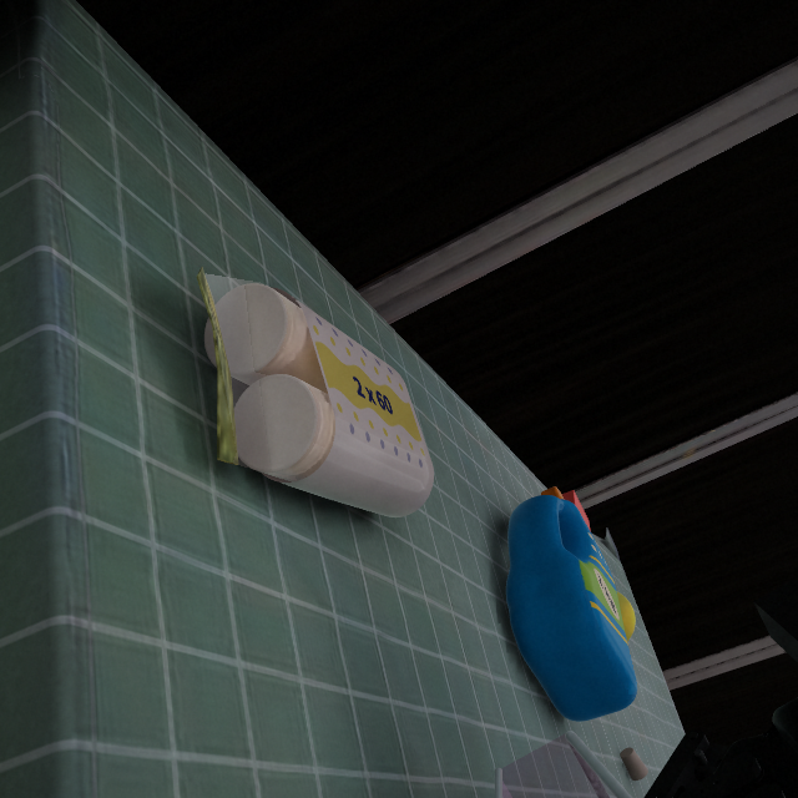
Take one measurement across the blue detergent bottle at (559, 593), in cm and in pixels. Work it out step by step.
Real size ≈ 19.9 cm
Endpoints: (535, 496), (591, 719)
Size in the image = √((591 − 535)² + (719 − 496)²) = 230 px
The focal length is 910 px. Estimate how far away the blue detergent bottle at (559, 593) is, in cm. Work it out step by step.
Distance = focal length × real size ÷ size in the image = 910 × 19.9 ÷ 230 = 78.7 cm
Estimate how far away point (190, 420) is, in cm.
40.5
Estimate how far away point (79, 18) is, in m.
0.481
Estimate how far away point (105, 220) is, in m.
0.410
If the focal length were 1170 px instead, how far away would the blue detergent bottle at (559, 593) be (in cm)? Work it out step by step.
Distance = focal length × real size ÷ size in the image = 1170 × 19.9 ÷ 230 = 101.2 cm
